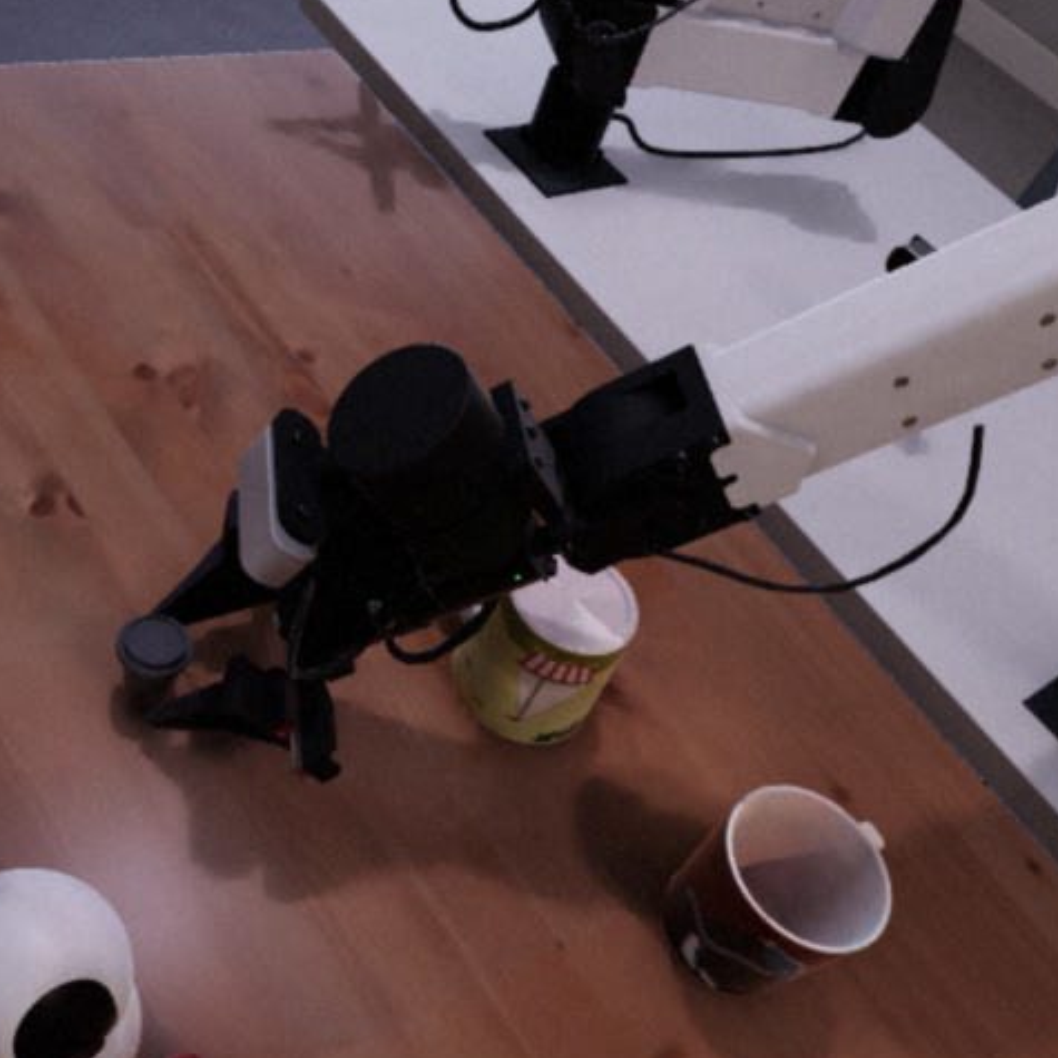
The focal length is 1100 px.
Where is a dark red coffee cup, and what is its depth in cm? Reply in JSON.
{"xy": [796, 869], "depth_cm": 54.8}
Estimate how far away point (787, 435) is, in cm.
41.5
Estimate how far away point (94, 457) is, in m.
0.627
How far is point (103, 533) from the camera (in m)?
0.598
